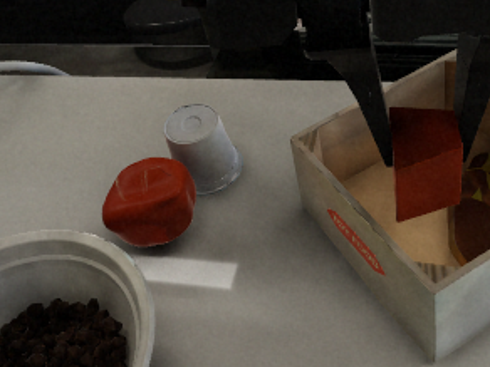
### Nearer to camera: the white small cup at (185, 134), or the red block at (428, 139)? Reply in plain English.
Looks like the red block.

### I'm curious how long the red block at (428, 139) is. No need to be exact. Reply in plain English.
5 centimeters or so.

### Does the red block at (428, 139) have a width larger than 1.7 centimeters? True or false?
True

